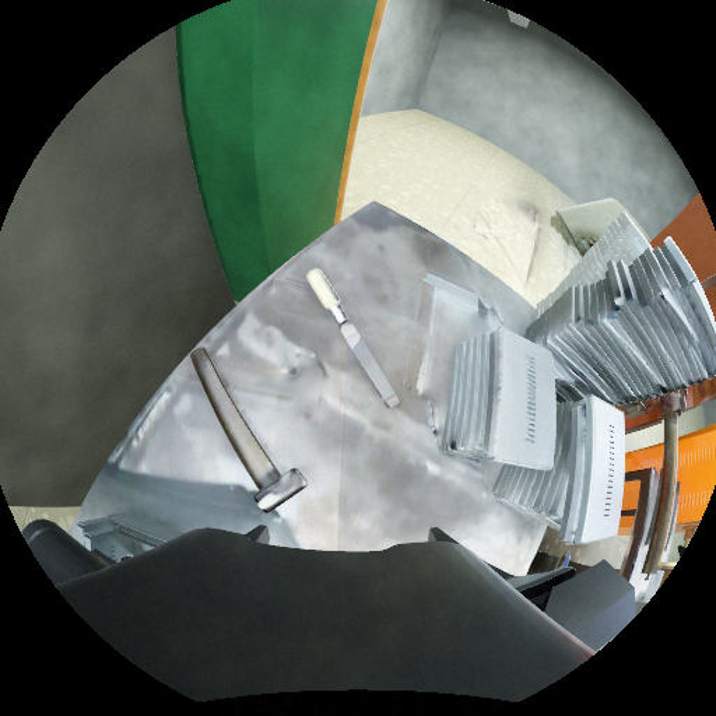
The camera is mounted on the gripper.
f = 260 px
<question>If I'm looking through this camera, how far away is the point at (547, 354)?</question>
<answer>30.5 centimeters.</answer>
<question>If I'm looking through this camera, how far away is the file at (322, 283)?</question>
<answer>37.7 centimeters.</answer>
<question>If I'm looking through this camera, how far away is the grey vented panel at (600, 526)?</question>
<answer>15.7 centimeters.</answer>
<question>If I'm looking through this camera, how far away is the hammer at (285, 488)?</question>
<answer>25.6 centimeters.</answer>
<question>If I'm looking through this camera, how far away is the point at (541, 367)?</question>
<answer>29.4 centimeters.</answer>
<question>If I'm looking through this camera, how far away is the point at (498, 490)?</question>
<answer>31.4 centimeters.</answer>
